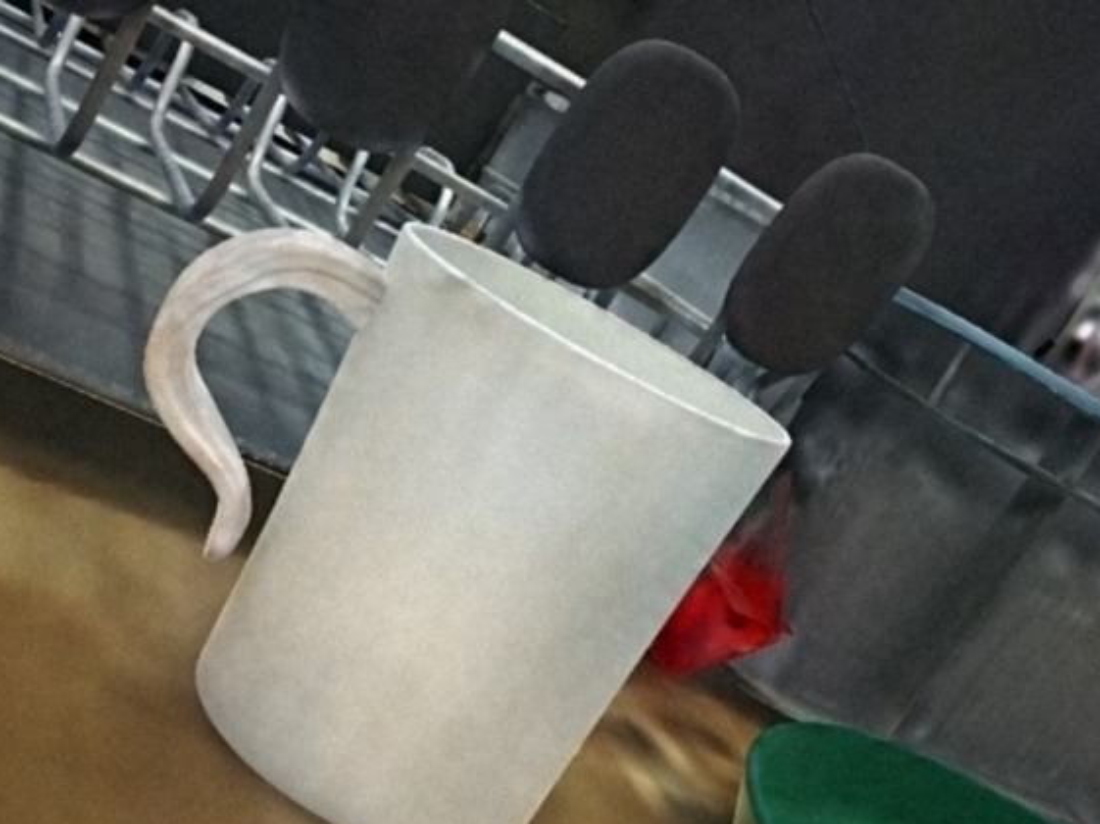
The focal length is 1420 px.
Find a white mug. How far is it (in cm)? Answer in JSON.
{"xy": [432, 620], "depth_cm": 20.9}
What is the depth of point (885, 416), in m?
0.387
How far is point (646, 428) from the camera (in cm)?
20.1
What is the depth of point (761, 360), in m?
0.352
